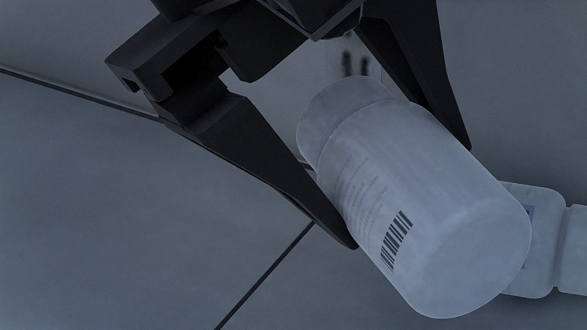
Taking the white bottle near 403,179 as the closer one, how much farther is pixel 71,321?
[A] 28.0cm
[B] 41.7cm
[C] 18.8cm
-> C
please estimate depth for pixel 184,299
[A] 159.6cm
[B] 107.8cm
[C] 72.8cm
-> C
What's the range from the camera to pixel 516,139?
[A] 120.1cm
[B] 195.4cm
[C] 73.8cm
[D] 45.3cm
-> C
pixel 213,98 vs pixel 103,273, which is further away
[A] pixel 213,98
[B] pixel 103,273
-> B
